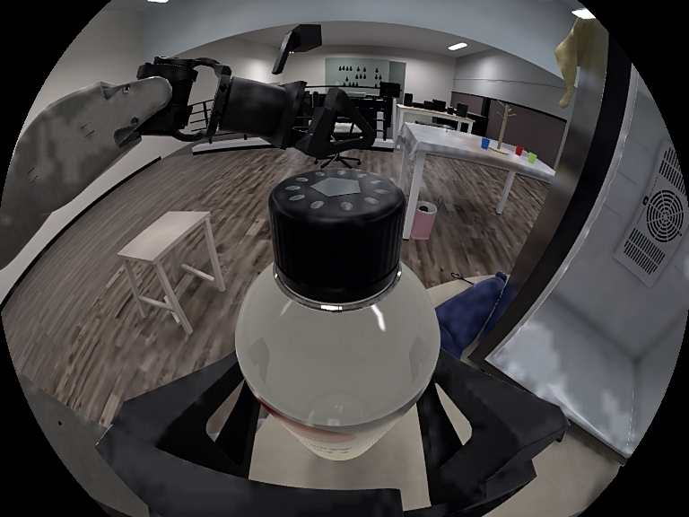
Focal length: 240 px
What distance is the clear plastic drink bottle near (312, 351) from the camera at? Looks like 0.051m.
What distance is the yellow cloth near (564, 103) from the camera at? Looks like 0.173m.
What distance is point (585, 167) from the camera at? Looks like 0.106m.
